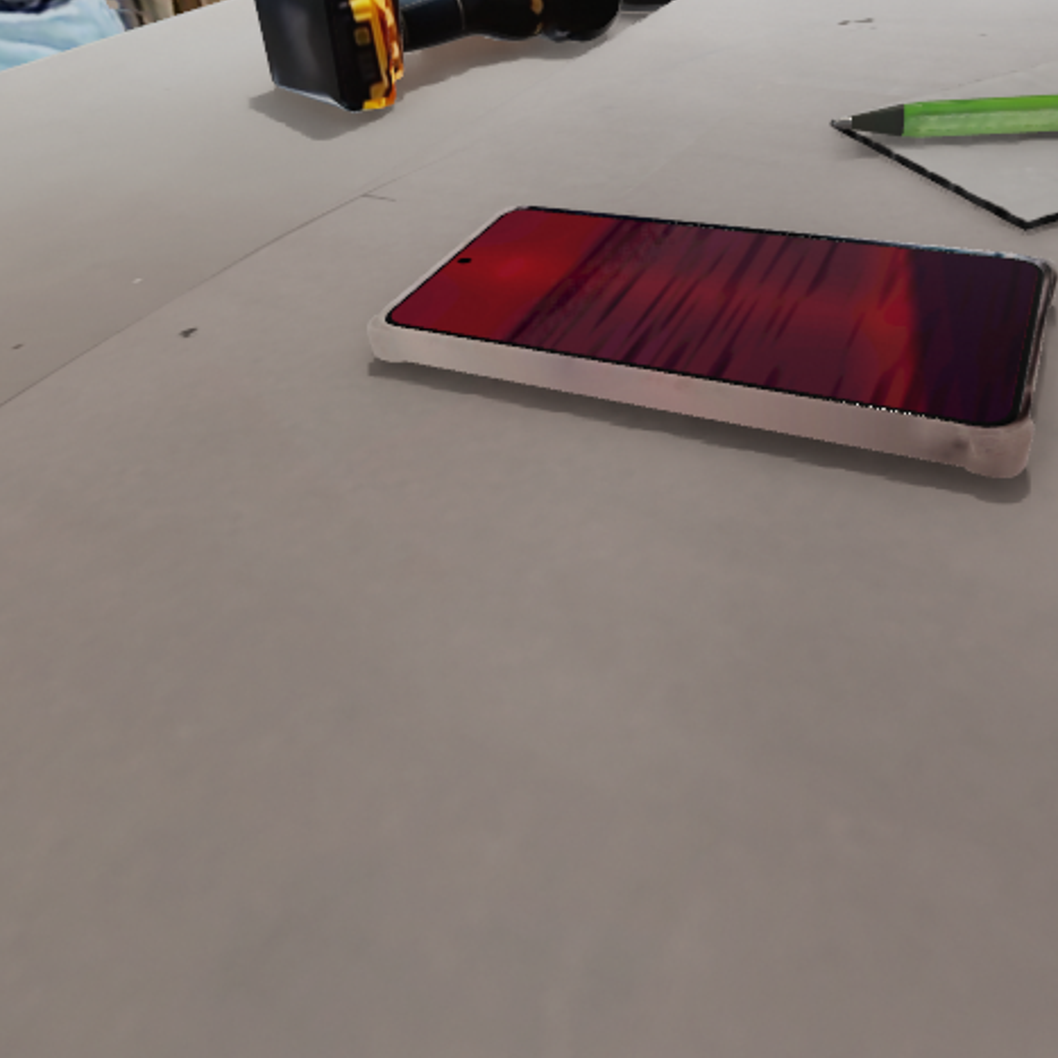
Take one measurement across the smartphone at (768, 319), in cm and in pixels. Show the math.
Actual size ≈ 16.5 cm
Edges: (444, 257), (1037, 371)
Size in the image = √((1037 − 444)² + (371 − 257)²) = 604 px
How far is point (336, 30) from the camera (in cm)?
48.6
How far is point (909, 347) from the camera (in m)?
0.213
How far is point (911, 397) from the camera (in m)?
0.198
